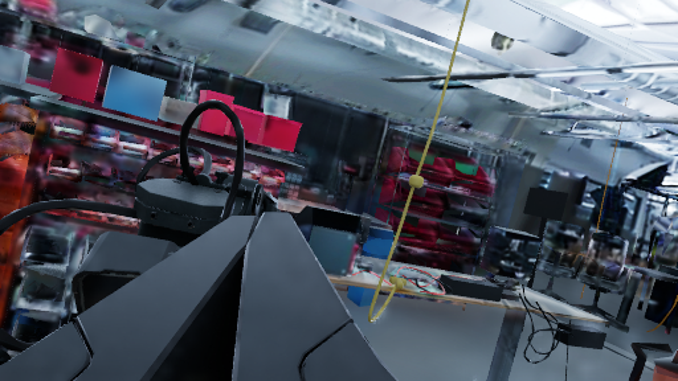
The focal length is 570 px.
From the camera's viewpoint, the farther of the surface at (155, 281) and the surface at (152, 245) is the surface at (152, 245).
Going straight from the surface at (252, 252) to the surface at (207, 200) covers 296mm.
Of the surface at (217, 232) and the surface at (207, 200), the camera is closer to the surface at (217, 232).
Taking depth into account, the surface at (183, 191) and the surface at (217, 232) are 300mm apart.
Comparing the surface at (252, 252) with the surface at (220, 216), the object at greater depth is the surface at (220, 216).
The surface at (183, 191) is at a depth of 362mm.
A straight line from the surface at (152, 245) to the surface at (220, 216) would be 58mm long.
